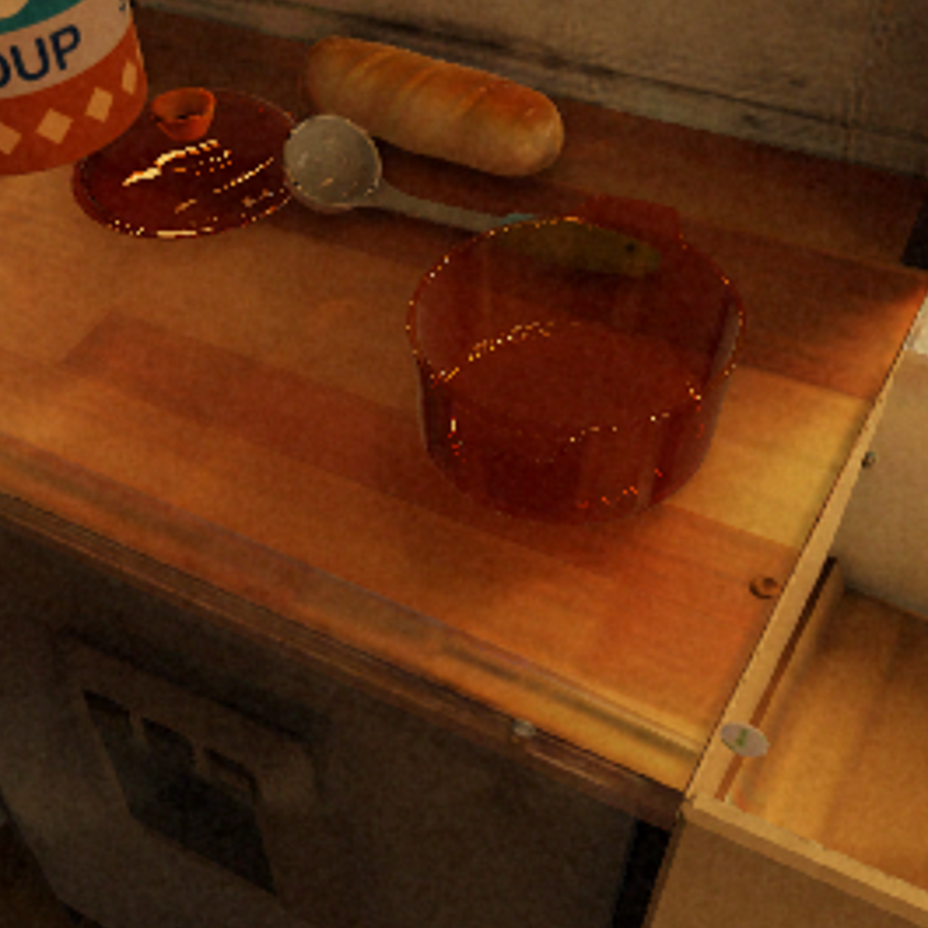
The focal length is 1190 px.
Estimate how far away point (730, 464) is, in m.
0.319
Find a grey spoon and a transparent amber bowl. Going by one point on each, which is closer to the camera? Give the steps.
Grey spoon: at (344, 180), depth ≈ 40.7 cm
Transparent amber bowl: at (604, 337), depth ≈ 35.0 cm
Compare the depths: 35.0 < 40.7
Closer to the camera: transparent amber bowl
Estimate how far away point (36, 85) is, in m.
0.293
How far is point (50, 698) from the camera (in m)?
0.502
